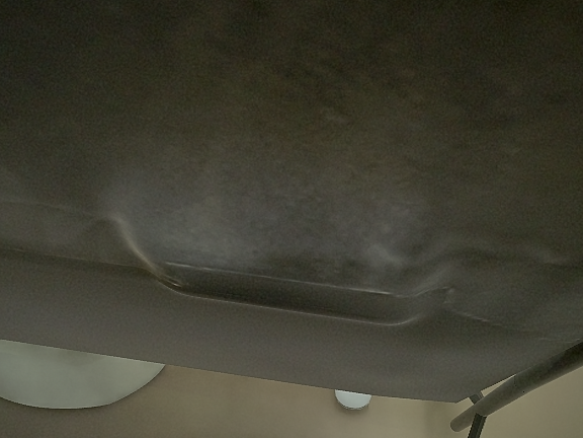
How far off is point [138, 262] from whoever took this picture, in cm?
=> 39.4 cm.
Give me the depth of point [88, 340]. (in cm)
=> 78.0 cm.
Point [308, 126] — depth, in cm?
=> 24.9 cm.
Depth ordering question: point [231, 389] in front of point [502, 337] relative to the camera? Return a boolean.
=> False
